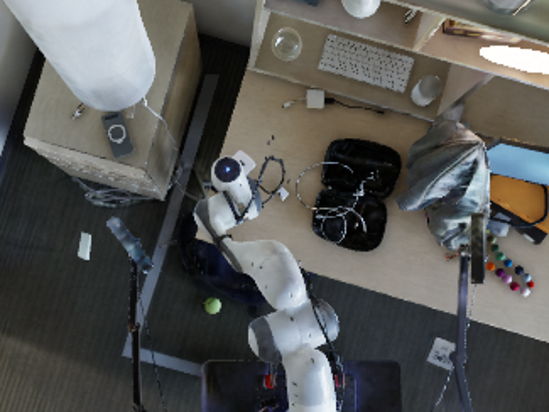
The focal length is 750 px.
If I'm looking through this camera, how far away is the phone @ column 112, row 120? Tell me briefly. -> Depth: 232 cm.
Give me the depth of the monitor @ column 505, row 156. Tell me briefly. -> Approximately 197 cm.
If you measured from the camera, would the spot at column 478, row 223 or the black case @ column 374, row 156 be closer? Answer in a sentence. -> The spot at column 478, row 223 is closer to the camera.
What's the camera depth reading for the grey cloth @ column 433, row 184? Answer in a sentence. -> It's 202 cm away.
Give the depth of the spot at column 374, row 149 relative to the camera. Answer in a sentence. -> The spot at column 374, row 149 sits about 233 cm away.
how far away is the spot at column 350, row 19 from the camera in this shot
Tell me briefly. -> Maybe 188 cm.
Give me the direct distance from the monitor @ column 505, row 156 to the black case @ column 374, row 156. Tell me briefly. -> Estimated: 46 cm.
